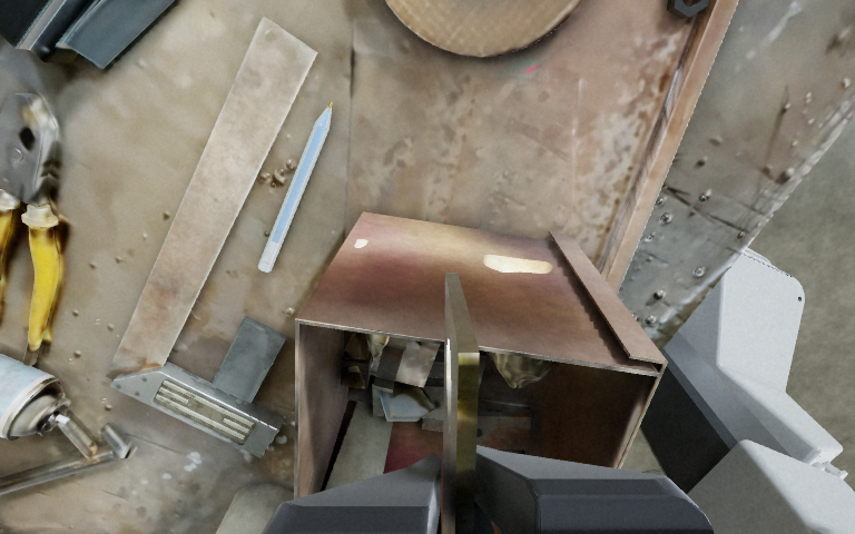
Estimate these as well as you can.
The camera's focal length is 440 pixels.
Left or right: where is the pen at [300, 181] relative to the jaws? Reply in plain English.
With the gripper as reference, the pen at [300, 181] sits to the left.
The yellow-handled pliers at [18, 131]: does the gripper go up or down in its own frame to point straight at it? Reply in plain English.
For pointing at the yellow-handled pliers at [18, 131], the required vertical shift in gripper coordinates is up.
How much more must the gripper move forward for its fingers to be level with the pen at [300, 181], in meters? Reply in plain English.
The axial distance from the jaws to the pen at [300, 181] is 0.189 meters.
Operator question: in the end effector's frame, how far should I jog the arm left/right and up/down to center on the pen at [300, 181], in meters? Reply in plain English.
The sideways and vertical offset from the gripper's axis to the pen at [300, 181] is 0.095 meters to the left and 0.109 meters up.
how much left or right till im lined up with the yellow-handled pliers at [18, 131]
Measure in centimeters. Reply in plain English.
Laterally, the yellow-handled pliers at [18, 131] lies away from the gripper tips by 28.5 centimeters to the left.
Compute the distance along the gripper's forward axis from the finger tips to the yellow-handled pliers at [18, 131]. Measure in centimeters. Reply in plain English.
Measured along the approach axis, the fingertips are short of the yellow-handled pliers at [18, 131] by 18.3 centimeters.
